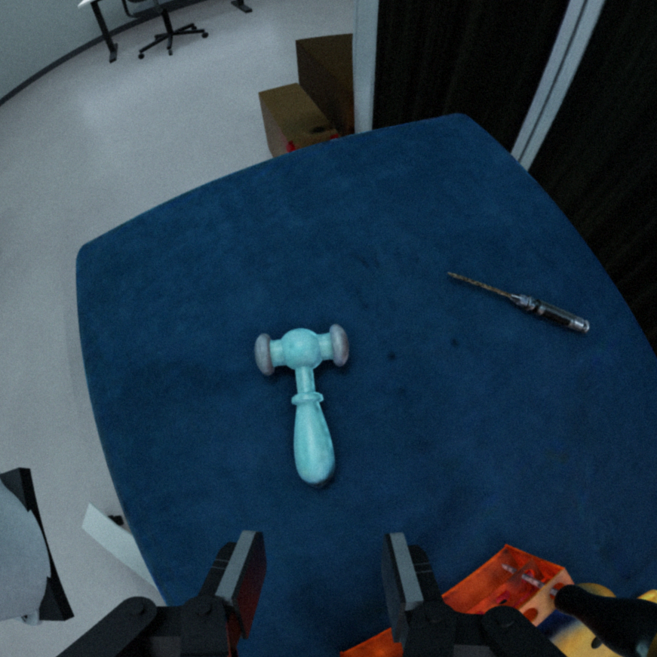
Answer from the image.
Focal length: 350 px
the small screwdriver at [540, 305] depth - 30.1 centimetres
the black screwdriver at [615, 612] distance from lens - 8.3 centimetres
the light blue toy hammer at [314, 434] depth - 25.0 centimetres
